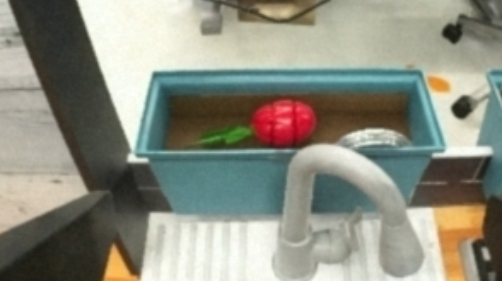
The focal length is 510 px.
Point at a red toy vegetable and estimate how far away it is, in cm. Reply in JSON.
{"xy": [272, 126], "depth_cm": 44.8}
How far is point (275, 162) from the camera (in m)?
0.426
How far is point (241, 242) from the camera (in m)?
0.538
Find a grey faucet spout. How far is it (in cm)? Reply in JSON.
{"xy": [403, 263], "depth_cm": 36.6}
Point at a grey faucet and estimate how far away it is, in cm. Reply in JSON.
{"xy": [289, 264], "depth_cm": 48.0}
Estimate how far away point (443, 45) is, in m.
1.663
